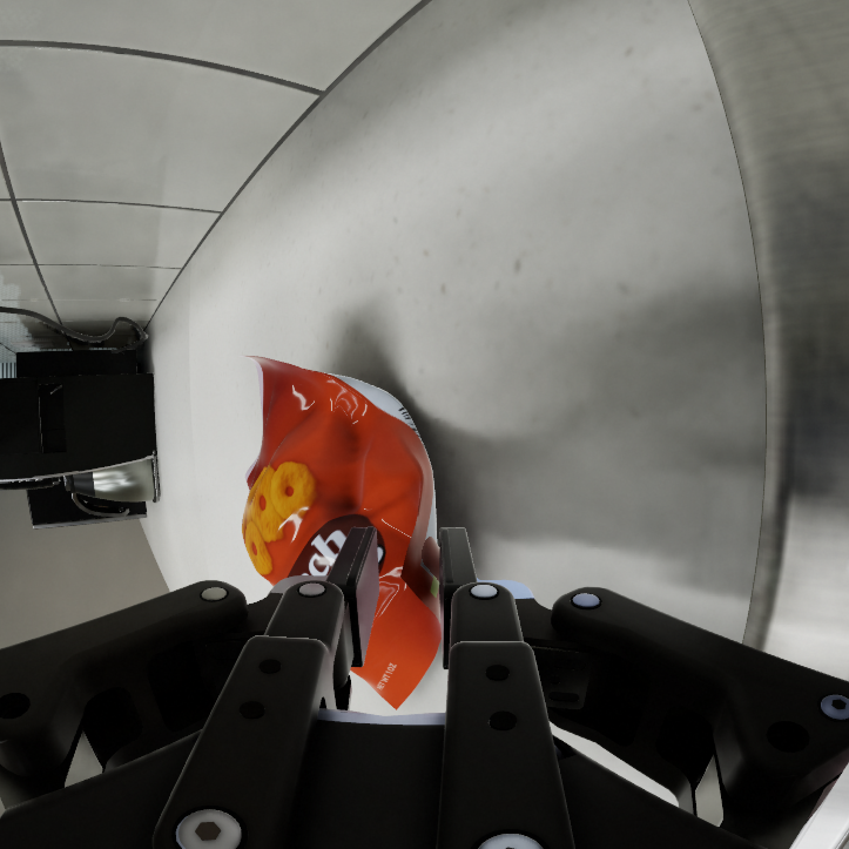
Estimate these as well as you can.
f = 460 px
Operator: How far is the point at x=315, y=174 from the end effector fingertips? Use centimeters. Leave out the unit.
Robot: 21.2
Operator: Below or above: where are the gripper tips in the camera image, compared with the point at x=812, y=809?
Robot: above
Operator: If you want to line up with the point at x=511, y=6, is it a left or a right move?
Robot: right
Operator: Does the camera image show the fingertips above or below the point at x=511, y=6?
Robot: below
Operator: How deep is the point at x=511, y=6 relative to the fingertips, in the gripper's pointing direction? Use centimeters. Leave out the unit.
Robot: 1.4
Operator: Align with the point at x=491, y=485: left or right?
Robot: right
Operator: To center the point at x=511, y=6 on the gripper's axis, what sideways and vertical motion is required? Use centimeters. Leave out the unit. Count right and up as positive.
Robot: [3.5, 18.7]
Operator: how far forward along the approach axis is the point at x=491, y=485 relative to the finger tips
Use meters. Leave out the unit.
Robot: 0.022
